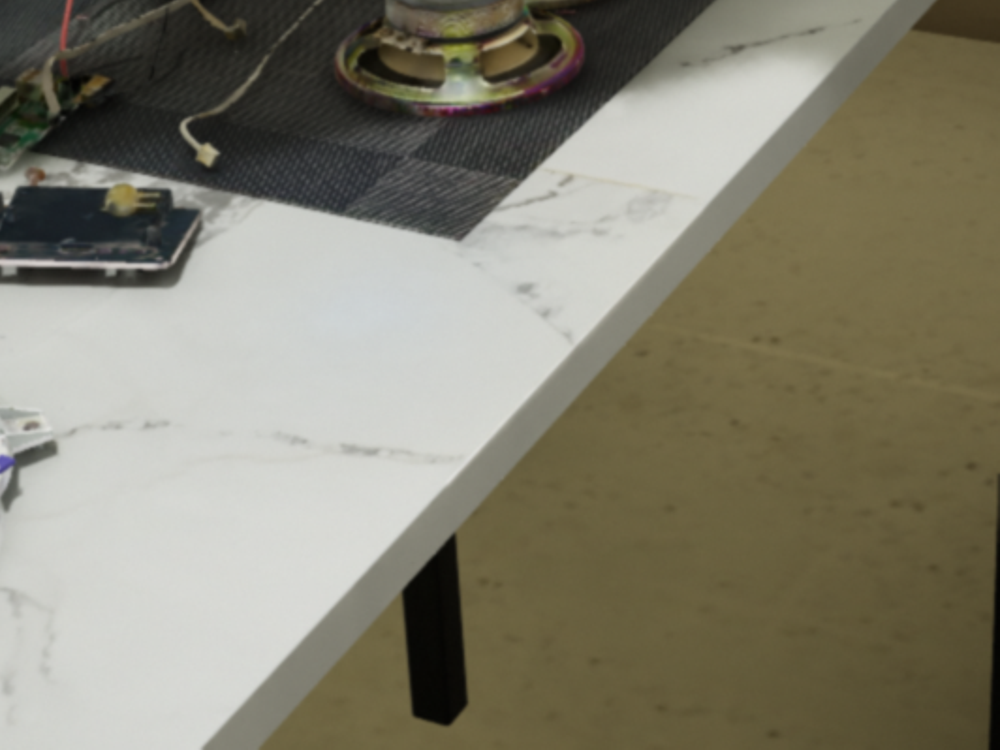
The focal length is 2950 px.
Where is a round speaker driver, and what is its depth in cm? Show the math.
Location: (512, 55)
Opposite edges: (348, 36), (580, 36)
Apparent size = 580 − 348 = 232 px
Physical size ≈ 8.7 cm
Distance from the camera = focal length × physical size ÷ apparent size = 2950 × 8.7 ÷ 232 = 110.6 cm
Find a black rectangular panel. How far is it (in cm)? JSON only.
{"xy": [79, 226], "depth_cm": 97.0}
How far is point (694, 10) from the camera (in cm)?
110.7
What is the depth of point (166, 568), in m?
0.812
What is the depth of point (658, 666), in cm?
205.7
